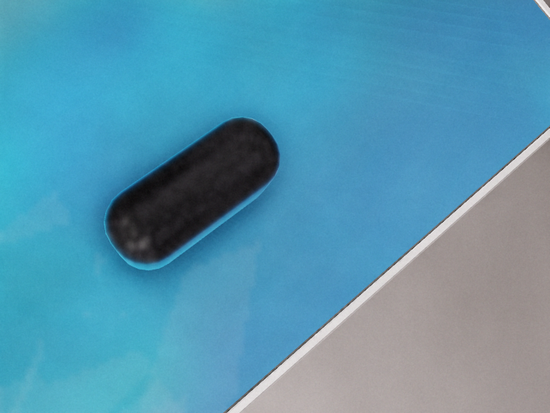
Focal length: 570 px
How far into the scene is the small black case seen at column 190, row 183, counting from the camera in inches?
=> 6
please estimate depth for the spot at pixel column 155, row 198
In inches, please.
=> 6
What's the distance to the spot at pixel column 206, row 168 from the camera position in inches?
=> 6
